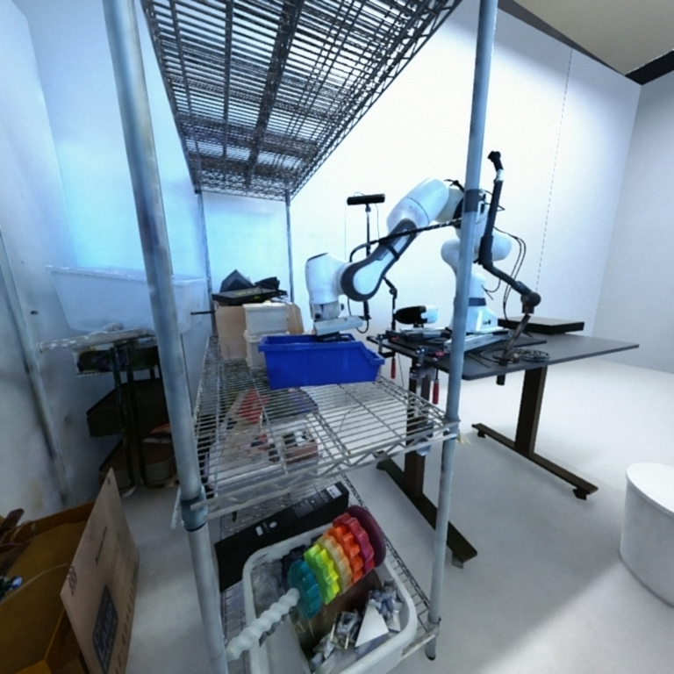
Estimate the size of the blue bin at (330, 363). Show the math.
Physical size ≈ 35.0 cm
Edge pixels: (266, 363), (378, 354)
Apparent size = √((378 − 266)² + (363 − 354)²) = 112 px
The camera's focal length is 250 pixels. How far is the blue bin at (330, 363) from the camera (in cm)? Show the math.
Distance from the camera = focal length × physical size ÷ apparent size = 250 × 35.0 ÷ 112 = 78.1 cm
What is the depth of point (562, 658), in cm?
69.2
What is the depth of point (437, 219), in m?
0.795
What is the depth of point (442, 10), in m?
0.494
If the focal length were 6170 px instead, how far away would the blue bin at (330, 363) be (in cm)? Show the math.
Distance from the camera = focal length × physical size ÷ apparent size = 6170 × 35.0 ÷ 112 = 1928.1 cm
